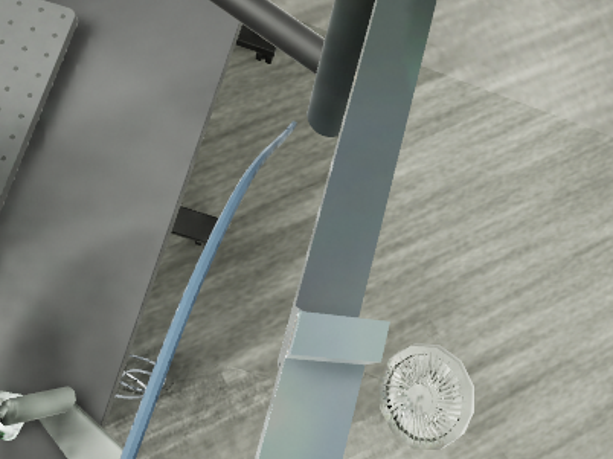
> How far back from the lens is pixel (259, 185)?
About 1.52 m
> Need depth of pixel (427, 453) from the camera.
About 1.41 m
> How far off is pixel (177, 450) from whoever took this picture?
About 1.36 m
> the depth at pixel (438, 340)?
About 1.47 m
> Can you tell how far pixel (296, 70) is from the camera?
About 1.60 m
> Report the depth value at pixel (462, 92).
About 1.63 m
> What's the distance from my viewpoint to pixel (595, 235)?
About 1.58 m
